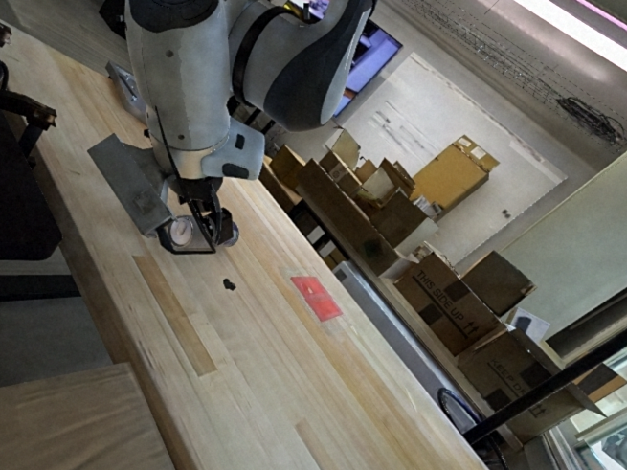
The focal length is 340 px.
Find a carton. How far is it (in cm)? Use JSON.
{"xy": [391, 226], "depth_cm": 153.7}
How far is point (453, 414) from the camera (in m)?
1.34
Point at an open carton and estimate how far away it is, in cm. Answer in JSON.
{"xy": [362, 177], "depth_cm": 204.2}
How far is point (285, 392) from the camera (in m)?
0.48
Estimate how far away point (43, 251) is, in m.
0.34
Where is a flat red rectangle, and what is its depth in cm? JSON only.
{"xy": [338, 317], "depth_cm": 83.3}
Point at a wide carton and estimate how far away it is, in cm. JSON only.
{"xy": [433, 298], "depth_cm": 159.3}
